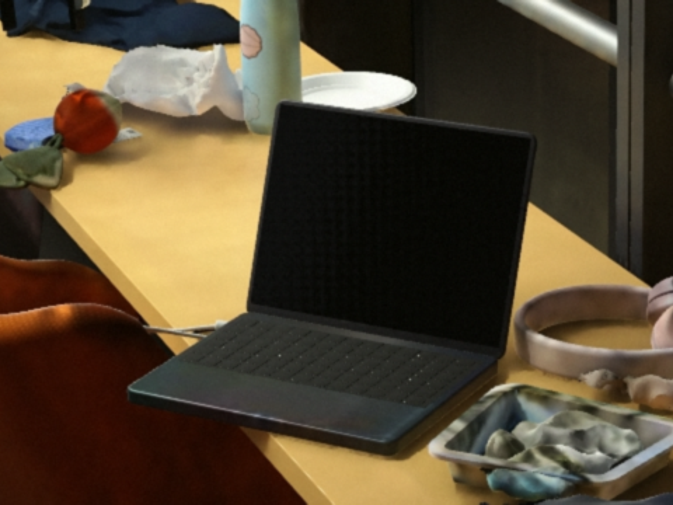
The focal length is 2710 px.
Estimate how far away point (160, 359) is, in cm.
249.0
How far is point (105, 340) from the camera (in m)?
2.457
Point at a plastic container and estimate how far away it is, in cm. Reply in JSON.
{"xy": [499, 445], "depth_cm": 220.8}
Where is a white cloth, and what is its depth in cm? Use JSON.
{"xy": [192, 73], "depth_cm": 319.4}
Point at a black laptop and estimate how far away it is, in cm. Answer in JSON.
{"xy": [408, 316], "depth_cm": 248.6}
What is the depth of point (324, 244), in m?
2.531
